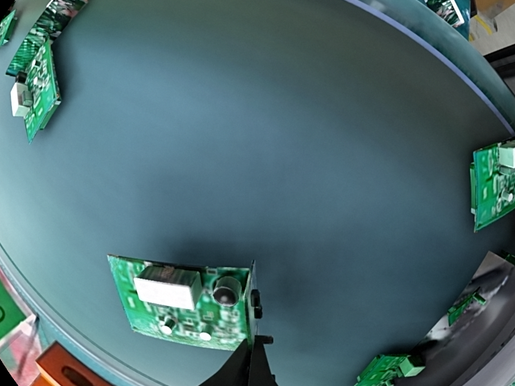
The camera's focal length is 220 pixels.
To aim straight at the circuit board at (380, 368), how far up or down in the end effector's frame should the gripper travel?
a: 76 millimeters up
b: 76 millimeters down
b: 76 millimeters down
How far must you still advance to be level with the circuit board at (380, 368)?
a: 46 millimeters
b: 27 millimeters
b: 27 millimeters
How far should the hand move laterally to line up with the circuit board at (380, 368)?
a: 99 millimeters to the left
b: 99 millimeters to the right
b: 99 millimeters to the right
